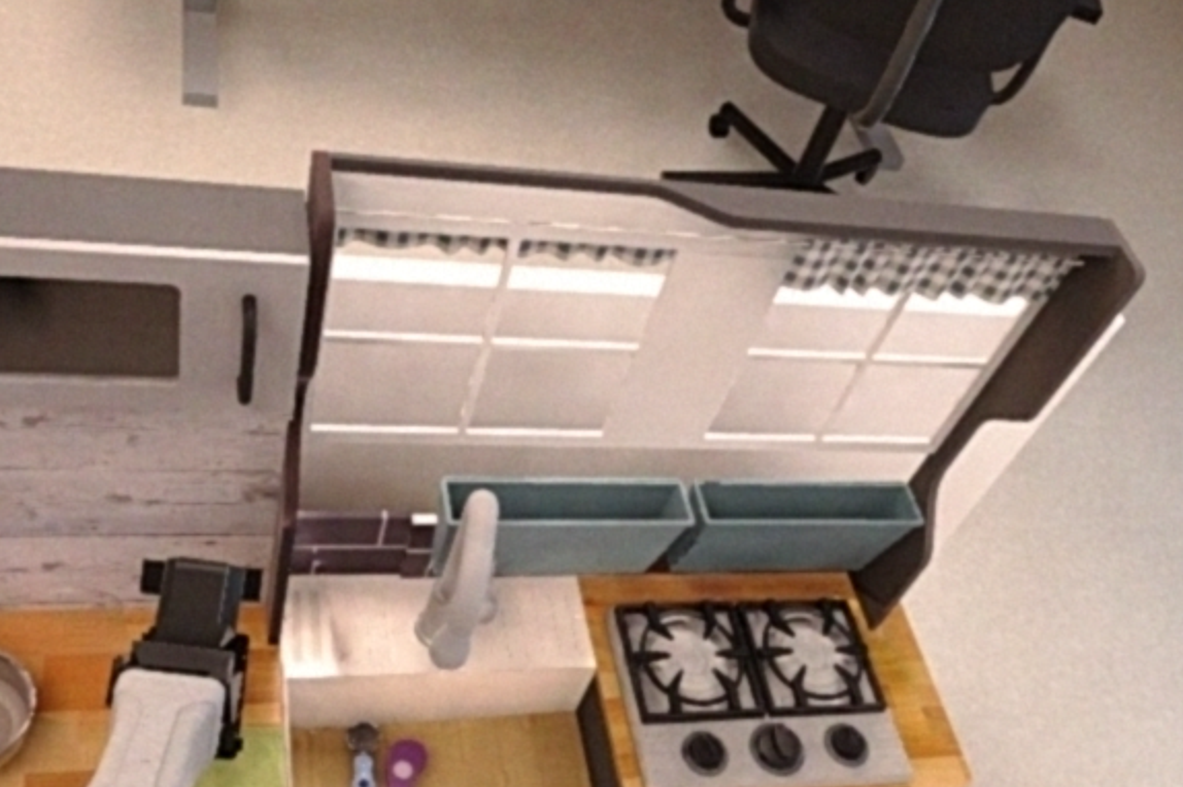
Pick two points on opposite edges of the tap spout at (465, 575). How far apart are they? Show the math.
Physical size ~ 15.9 cm
Opposite edges: (442, 669), (487, 490)
Apparent size = sqrt((487 - 442)**2 + (669 - 490)**2) = 185 px
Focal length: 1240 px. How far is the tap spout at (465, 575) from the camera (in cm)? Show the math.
Distance from the camera = focal length * physical size / apparent size = 1240 * 15.9 / 185 = 106.6 cm
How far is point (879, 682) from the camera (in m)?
1.322
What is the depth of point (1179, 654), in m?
2.222
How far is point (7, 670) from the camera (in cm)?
109.5
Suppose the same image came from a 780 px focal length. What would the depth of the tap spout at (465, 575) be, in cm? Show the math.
Distance from the camera = focal length * physical size / apparent size = 780 * 15.9 / 185 = 67.0 cm
